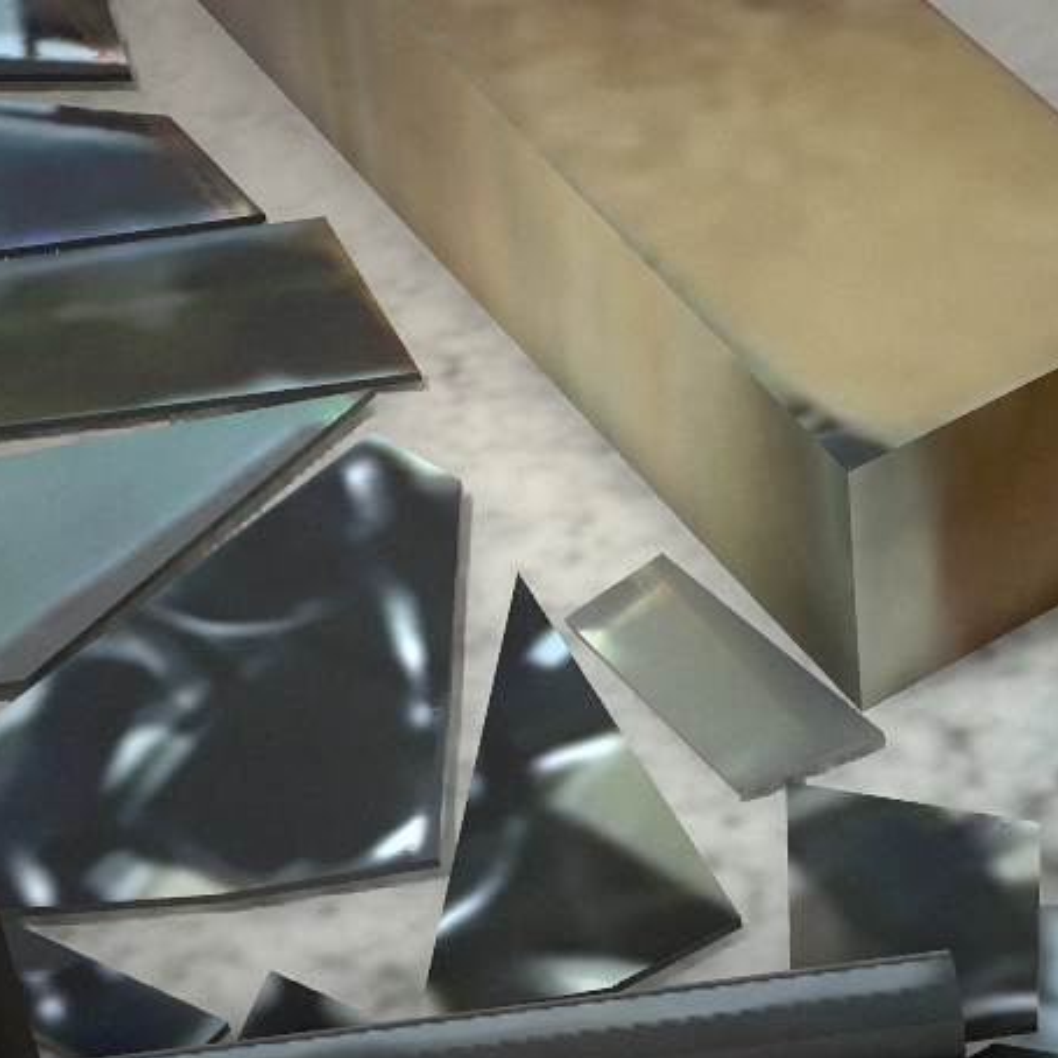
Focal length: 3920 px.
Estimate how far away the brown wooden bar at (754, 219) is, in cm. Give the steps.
True size ≈ 4.9 cm
Edges: (566, 396), (960, 28)
Size in the image = √((960 - 566)² + (396 - 28)²) = 539 px
Depth = focal length · true size / size in the image = 3920 · 4.9 / 539 = 35.6 cm
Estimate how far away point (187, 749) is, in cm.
33.7
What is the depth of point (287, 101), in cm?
41.0
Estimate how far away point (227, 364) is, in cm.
37.6
